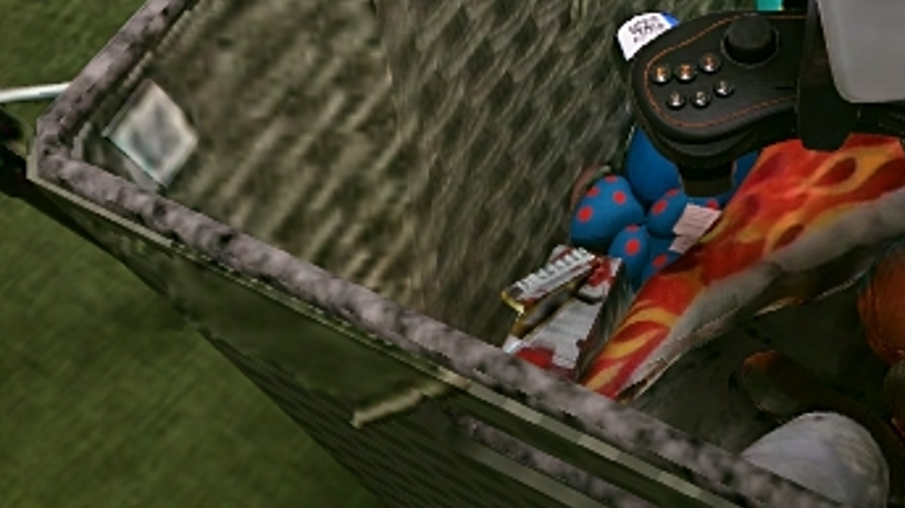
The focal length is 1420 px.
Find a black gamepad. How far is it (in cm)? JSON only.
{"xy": [722, 75], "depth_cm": 54.6}
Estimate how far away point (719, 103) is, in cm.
54.1
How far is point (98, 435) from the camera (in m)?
0.789
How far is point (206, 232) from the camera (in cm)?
41.9
